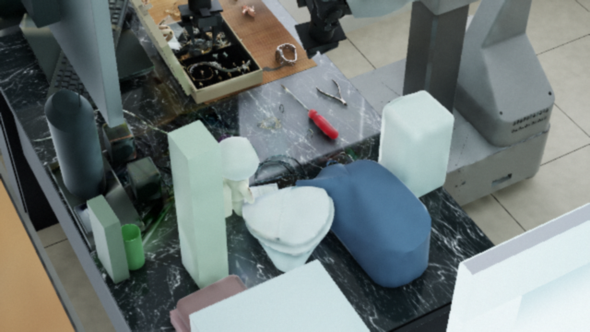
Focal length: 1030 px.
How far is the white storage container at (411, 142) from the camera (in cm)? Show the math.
True span ≈ 14.9 cm
Edges: (380, 138), (449, 148)
Span in pixels = √((449 − 380)² + (148 − 138)²) = 70 px
Depth = focal length × true span ÷ span in pixels = 1030 × 14.9 ÷ 70 = 219.2 cm
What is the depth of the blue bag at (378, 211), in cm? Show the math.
True span ≈ 18.3 cm
Edges: (341, 242), (408, 188)
Span in pixels = √((408 − 341)² + (242 − 188)²) = 86 px
Depth = focal length × true span ÷ span in pixels = 1030 × 18.3 ÷ 86 = 219.2 cm
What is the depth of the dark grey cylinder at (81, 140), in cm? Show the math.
True span ≈ 9.9 cm
Edges: (55, 148), (98, 136)
Span in pixels = √((98 − 55)² + (148 − 136)²) = 45 px
Depth = focal length × true span ÷ span in pixels = 1030 × 9.9 ÷ 45 = 226.6 cm
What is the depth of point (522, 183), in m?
3.344
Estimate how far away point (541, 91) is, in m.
3.085
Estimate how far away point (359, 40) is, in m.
3.842
